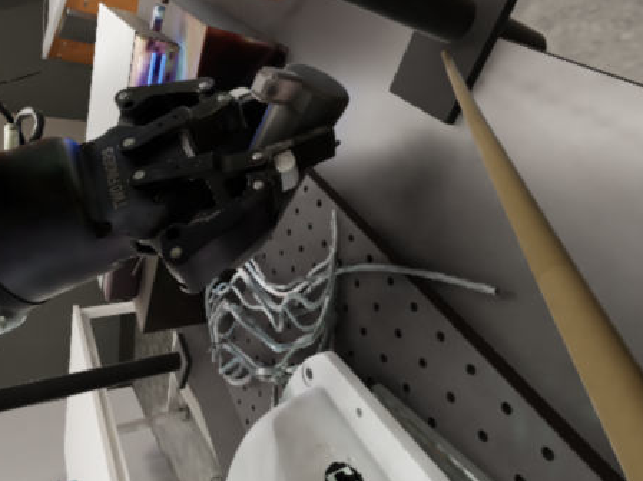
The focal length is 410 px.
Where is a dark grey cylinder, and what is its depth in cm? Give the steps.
Pixel: (292, 112)
Endpoints: (267, 106), (346, 106)
Apparent size = 346 - 267 = 79 px
Actual size: about 4.4 cm
Depth = focal length * actual size / apparent size = 410 * 4.4 / 79 = 22.8 cm
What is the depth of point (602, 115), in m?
0.201
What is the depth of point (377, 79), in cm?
32.7
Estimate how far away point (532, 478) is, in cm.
21.0
